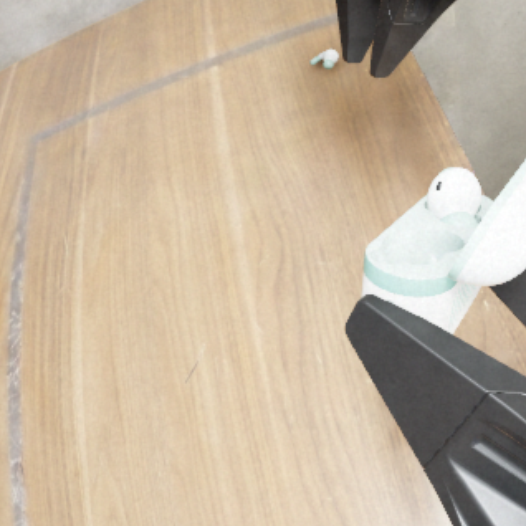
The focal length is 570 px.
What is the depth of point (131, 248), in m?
0.53
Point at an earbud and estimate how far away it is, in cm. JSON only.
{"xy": [452, 205], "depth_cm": 14.6}
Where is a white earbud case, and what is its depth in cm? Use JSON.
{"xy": [463, 258], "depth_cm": 10.9}
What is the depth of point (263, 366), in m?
0.44
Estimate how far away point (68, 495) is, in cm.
41.7
